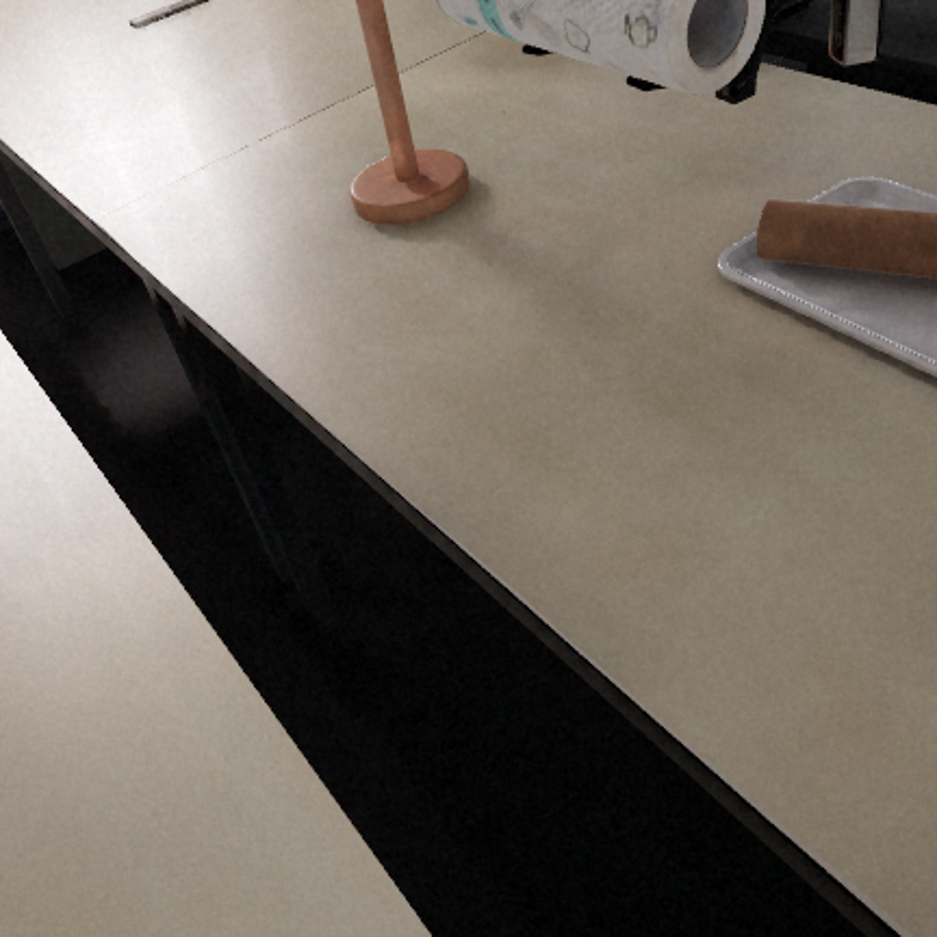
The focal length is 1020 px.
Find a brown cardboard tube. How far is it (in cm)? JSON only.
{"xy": [899, 252], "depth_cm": 79.7}
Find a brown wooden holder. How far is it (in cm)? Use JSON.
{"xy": [408, 181], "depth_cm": 108.0}
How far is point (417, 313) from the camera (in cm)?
93.0
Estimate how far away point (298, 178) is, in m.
1.19
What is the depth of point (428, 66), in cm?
136.9
